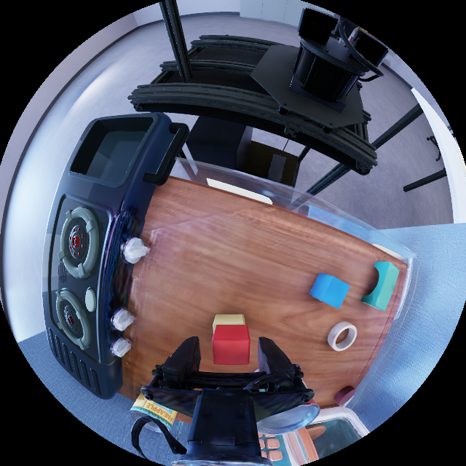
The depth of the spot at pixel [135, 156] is 6 inches.
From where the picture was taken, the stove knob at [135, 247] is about 6 inches away.
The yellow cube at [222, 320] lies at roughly 6 inches from the camera.
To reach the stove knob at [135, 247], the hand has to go left.
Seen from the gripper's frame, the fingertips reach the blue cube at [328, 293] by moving 4 inches right, 2 inches up and 1 inch forward.
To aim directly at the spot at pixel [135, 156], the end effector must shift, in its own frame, up.
